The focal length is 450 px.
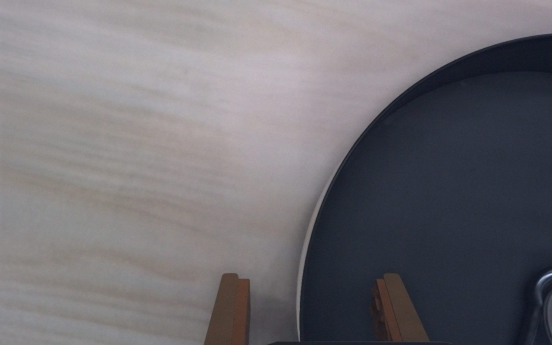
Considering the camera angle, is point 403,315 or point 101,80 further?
point 101,80

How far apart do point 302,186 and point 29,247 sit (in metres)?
0.092

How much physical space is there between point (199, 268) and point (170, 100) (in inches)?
2.25

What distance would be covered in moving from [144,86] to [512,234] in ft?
0.433

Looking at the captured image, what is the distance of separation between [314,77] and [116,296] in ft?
0.322

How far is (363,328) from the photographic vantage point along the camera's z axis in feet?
0.473

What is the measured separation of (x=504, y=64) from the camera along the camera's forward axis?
144mm

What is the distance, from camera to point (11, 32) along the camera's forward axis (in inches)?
6.11

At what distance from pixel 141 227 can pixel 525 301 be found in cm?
12.7

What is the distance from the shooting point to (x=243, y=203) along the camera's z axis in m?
0.150

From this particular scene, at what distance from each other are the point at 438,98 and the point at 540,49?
3.2cm

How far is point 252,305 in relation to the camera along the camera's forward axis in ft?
0.482

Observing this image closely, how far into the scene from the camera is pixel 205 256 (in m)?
0.148

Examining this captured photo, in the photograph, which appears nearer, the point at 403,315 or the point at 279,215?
the point at 403,315

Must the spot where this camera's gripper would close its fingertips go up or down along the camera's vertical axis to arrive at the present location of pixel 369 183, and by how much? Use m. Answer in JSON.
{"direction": "up", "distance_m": 0.029}

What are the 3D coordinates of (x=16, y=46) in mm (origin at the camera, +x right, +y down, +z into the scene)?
(-89, -43, 155)

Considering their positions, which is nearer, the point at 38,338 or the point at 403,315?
the point at 403,315

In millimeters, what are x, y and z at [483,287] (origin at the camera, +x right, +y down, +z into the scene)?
(67, 37, 145)

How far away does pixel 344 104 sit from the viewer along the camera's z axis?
0.501 feet

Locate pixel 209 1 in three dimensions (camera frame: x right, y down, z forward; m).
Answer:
(-0.023, -0.059, 0.156)

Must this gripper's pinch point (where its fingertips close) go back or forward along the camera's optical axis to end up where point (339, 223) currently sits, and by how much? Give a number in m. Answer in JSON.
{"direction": "forward", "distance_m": 0.024}

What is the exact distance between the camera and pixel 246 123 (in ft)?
0.499

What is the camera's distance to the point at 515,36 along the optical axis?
0.507 ft

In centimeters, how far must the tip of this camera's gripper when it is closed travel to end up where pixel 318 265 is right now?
2.3

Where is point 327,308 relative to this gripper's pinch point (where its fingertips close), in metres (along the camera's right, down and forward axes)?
(0.007, 0.011, 0.022)
